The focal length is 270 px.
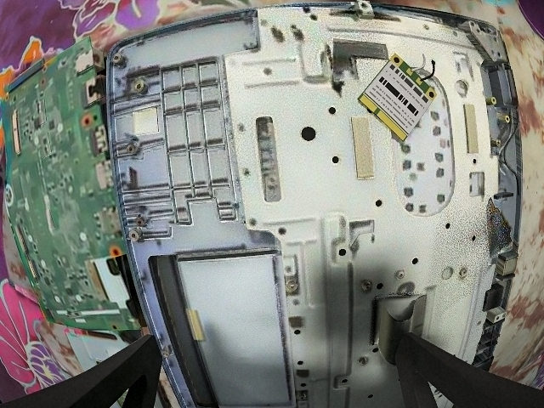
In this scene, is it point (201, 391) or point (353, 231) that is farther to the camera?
point (201, 391)

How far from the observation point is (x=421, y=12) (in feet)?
0.323

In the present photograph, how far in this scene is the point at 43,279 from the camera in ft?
0.436

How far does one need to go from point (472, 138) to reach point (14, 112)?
26.9 centimetres

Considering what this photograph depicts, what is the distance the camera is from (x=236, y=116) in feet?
0.344

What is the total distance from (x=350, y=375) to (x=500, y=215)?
0.402 feet

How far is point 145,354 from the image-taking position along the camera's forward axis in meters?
0.073

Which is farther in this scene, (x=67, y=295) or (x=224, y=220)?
(x=67, y=295)

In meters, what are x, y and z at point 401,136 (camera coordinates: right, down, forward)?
(0.055, -0.028, 0.104)

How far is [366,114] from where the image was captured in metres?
0.105

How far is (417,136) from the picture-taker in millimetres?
108

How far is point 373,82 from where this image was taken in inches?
3.90

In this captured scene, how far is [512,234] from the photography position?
4.64 inches

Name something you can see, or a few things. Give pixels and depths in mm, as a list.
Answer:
- green circuit board (45, 218): 126 mm

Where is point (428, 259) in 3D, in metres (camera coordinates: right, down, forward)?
(0.075, 0.027, 0.114)

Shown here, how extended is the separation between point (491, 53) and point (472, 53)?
12mm

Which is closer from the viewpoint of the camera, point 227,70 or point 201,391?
point 227,70

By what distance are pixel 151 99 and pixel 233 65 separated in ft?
0.131
